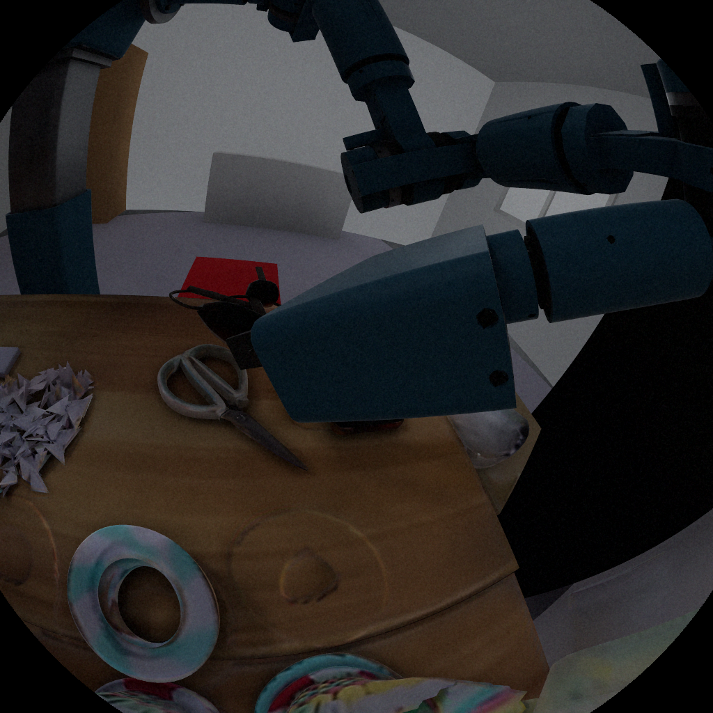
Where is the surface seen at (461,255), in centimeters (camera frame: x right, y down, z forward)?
(2.7, -2.6, 7.0)

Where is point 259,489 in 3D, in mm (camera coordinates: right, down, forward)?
(-75, 102, 203)

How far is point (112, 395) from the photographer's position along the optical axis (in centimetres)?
20.8

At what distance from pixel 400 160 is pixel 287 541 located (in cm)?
33.2

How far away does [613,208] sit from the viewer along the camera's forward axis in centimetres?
7.8

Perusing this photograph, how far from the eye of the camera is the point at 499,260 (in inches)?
4.06

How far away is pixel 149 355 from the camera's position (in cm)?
25.9

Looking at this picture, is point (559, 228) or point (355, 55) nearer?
point (559, 228)

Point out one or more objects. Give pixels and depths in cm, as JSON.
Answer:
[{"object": "scissors", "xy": [186, 359], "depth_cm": 25.6}, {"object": "turquoise white ring", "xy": [192, 600], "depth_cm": 10.1}]

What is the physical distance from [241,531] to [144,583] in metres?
0.085

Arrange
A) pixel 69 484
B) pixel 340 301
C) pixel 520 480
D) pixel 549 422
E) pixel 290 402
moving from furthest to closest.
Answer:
1. pixel 520 480
2. pixel 549 422
3. pixel 69 484
4. pixel 290 402
5. pixel 340 301

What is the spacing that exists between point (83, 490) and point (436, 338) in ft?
0.854

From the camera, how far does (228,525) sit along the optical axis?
172 millimetres

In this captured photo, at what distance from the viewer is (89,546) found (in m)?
0.095

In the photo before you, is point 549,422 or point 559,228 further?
point 549,422

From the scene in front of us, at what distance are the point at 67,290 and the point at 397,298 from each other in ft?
1.974

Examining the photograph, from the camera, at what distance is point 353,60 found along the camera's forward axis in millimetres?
194

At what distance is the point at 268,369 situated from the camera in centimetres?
10.4
